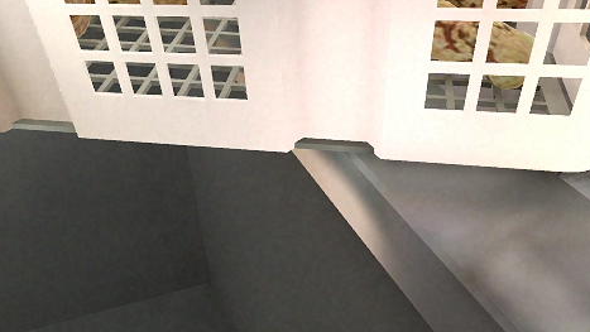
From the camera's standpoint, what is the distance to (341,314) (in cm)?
31.8

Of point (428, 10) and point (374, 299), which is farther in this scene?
point (374, 299)

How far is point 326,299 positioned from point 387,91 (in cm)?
14.4

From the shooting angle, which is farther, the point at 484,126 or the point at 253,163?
the point at 253,163

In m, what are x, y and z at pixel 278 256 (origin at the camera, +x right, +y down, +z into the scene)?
(-0.010, 0.052, 0.402)

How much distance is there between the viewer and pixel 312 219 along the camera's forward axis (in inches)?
12.47

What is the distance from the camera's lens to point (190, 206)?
26.18 inches

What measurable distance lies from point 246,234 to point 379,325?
20.8 cm

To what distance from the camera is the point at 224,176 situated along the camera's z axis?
0.489 meters

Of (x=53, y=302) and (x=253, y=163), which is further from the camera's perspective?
(x=53, y=302)

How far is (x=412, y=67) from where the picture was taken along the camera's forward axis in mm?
212

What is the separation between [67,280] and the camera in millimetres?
666

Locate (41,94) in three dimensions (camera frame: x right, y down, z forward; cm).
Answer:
(-9.7, -2.7, 25.6)

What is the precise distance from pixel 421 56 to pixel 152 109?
3.74 inches

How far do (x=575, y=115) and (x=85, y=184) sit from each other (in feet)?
1.580

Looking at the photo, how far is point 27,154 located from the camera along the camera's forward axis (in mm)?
572

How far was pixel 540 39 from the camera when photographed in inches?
7.83
